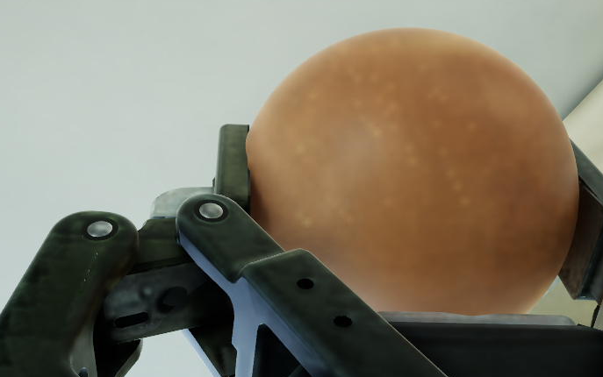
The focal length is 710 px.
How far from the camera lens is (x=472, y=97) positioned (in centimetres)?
12.8

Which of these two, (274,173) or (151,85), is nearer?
(274,173)

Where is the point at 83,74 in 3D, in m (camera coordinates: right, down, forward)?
(-0.081, -0.042, 0.257)

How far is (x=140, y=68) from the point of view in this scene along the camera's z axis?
258mm

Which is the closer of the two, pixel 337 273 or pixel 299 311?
pixel 299 311

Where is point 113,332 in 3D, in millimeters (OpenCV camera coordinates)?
(-32, 25, 119)

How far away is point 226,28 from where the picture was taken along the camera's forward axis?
25.3cm

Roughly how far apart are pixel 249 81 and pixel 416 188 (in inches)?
5.99

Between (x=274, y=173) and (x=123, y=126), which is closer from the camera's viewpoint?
(x=274, y=173)

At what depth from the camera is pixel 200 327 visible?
0.422ft

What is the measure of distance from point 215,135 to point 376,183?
0.521 feet

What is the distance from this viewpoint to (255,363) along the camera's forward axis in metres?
0.10

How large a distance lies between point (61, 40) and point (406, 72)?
0.16 metres

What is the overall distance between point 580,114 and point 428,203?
0.569 ft

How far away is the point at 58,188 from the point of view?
28.1 cm

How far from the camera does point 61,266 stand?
0.10 metres

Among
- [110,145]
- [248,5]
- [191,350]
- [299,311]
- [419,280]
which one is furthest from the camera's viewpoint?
[191,350]

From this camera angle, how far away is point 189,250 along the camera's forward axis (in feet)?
0.39

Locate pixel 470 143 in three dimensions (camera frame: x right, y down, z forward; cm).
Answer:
(2.9, -0.8, 12.4)

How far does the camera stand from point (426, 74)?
12.9 cm

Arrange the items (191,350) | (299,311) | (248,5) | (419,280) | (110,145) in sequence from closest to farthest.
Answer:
1. (299,311)
2. (419,280)
3. (248,5)
4. (110,145)
5. (191,350)

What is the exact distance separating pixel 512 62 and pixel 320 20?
0.396 feet

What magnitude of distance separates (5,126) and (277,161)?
17.2 cm
